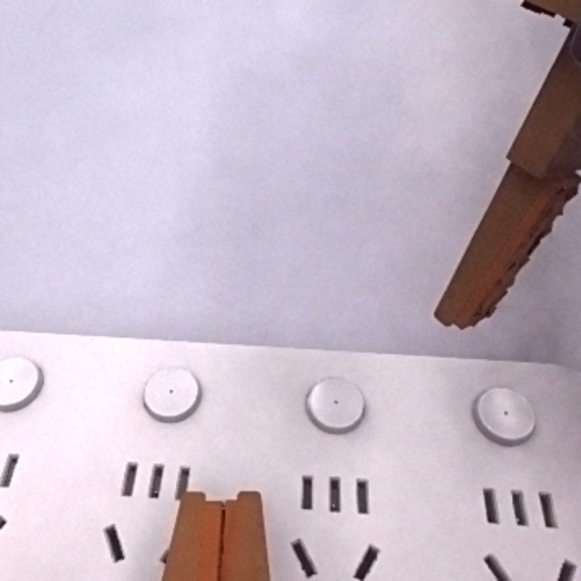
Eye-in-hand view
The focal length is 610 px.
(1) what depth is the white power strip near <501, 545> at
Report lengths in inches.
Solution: 5.5 inches
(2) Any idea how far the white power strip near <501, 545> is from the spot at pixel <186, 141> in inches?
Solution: 7.7 inches
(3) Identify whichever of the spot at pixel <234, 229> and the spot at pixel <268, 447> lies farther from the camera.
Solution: the spot at pixel <234, 229>
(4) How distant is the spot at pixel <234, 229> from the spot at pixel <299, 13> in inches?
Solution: 6.3 inches
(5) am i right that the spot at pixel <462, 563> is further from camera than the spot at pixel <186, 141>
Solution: no
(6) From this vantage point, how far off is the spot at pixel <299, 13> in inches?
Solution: 12.8 inches
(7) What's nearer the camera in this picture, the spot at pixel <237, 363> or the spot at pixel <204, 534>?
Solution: the spot at pixel <204, 534>
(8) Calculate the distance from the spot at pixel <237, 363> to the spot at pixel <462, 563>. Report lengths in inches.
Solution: 2.8 inches
